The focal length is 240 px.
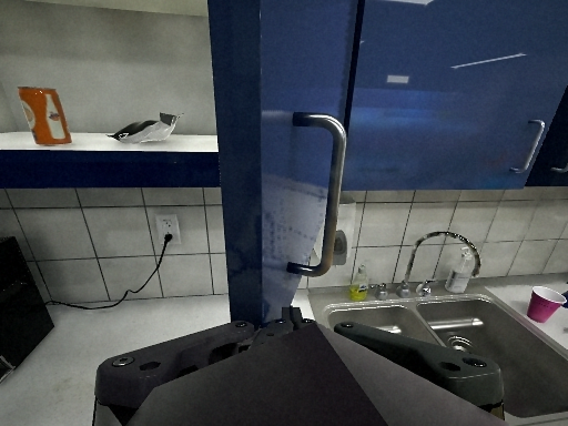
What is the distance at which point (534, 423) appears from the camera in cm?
63.4

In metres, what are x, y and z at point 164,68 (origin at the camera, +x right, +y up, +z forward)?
(-0.340, 0.412, 0.695)

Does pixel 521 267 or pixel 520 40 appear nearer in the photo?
pixel 520 40

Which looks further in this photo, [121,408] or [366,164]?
[366,164]

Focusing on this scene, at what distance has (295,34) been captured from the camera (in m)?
0.121

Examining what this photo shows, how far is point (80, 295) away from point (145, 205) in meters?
0.477

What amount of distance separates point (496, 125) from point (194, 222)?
88.9 cm

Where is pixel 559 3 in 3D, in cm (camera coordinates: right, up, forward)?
(49.2, 37.3, 43.6)

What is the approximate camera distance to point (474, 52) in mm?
449

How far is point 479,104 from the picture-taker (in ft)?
1.601

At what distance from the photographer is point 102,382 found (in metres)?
0.071

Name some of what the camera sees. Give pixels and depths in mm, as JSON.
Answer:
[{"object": "socket", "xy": [171, 225], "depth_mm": 881}, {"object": "pink cup", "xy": [546, 307], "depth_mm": 909}, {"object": "clear soap pump bottle", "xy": [464, 271], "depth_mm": 1043}, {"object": "black chip bag", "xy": [143, 129], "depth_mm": 531}, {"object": "faucet spout", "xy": [470, 246], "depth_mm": 861}, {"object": "dish soap bottle", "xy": [359, 281], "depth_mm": 980}]

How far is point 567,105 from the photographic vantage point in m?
0.513

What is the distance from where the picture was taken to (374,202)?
0.962 meters

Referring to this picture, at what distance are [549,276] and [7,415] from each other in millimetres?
2126

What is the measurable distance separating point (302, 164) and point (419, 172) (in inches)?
17.83

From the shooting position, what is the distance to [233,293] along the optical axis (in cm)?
13.5
